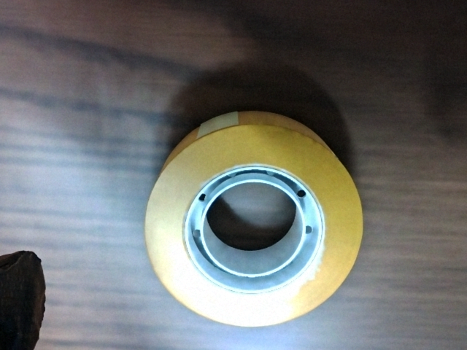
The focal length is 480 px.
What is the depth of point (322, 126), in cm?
13.1
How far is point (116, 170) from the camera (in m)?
0.135
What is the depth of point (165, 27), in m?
0.123
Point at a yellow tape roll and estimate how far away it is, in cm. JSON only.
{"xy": [206, 164], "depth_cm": 11.4}
